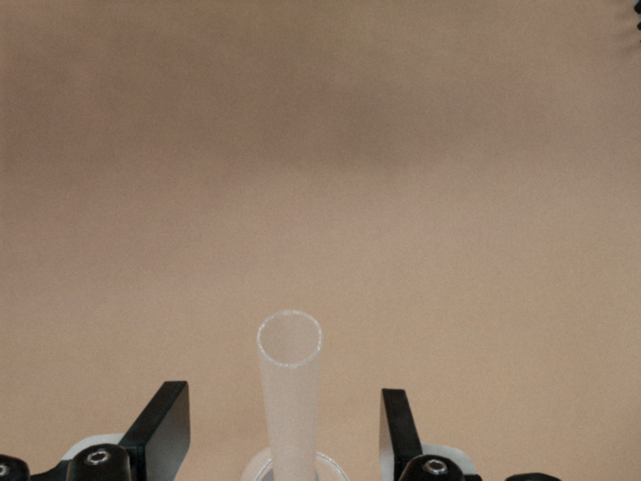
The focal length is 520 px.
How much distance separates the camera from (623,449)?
13.14 inches

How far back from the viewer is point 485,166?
0.368 metres

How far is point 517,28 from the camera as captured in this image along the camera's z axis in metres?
0.411

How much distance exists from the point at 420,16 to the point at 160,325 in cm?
29.2

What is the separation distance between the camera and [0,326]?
0.267 metres

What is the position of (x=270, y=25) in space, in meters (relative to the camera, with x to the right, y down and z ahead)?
(-0.035, -0.149, 0.356)

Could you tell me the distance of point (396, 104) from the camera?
364 millimetres

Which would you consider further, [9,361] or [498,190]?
[498,190]

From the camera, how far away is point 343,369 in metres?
0.304

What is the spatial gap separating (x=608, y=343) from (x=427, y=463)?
0.995 ft

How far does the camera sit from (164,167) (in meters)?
0.311

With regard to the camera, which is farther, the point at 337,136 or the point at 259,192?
the point at 337,136

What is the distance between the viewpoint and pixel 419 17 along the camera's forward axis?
39.0 cm

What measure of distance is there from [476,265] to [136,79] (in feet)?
0.818

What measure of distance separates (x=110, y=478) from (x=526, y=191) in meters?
0.338

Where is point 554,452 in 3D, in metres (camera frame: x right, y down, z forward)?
(0.146, 0.132, 0.322)

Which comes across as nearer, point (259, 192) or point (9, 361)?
point (9, 361)
